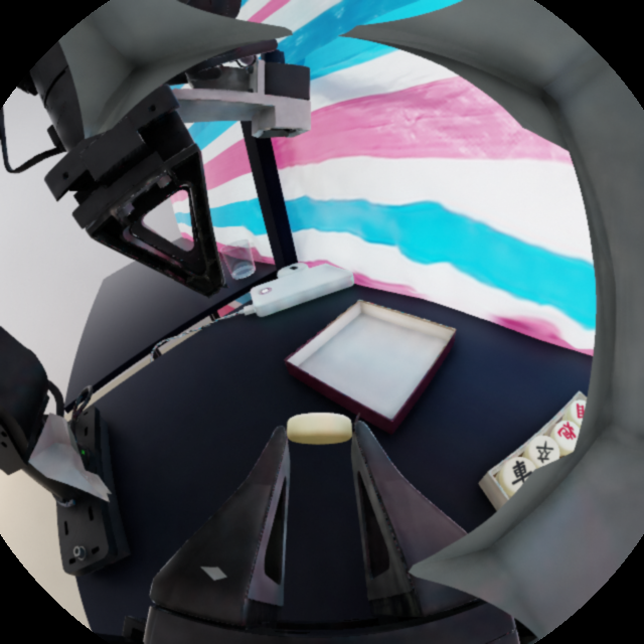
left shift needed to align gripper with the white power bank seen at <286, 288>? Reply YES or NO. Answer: YES
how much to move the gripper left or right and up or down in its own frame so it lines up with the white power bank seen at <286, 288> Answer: left 0.045 meters / down 0.053 meters
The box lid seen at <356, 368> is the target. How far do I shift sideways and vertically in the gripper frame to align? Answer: right 0.037 meters / down 0.072 meters
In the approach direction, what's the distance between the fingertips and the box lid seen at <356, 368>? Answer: 0.131 meters
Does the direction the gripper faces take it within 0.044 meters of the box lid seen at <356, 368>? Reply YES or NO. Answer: NO
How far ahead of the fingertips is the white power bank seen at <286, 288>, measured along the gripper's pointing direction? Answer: 0.293 meters
